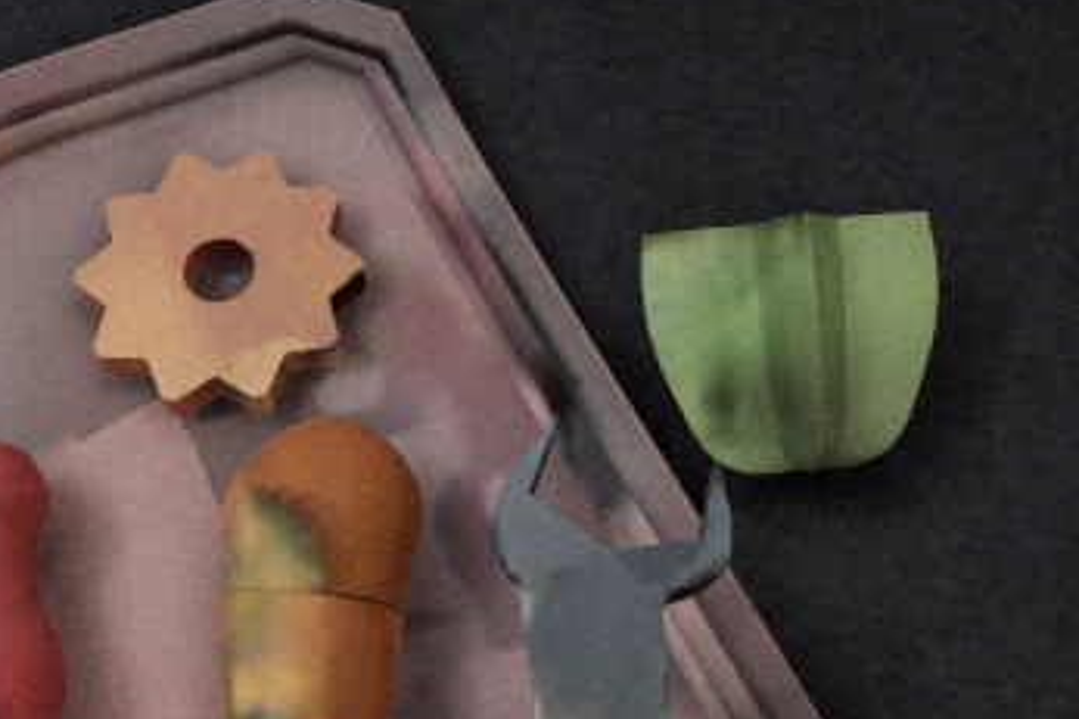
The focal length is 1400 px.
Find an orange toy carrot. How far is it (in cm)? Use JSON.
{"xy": [303, 708], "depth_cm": 21.1}
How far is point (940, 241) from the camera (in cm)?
28.2
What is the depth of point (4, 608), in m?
0.222
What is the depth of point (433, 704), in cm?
23.8
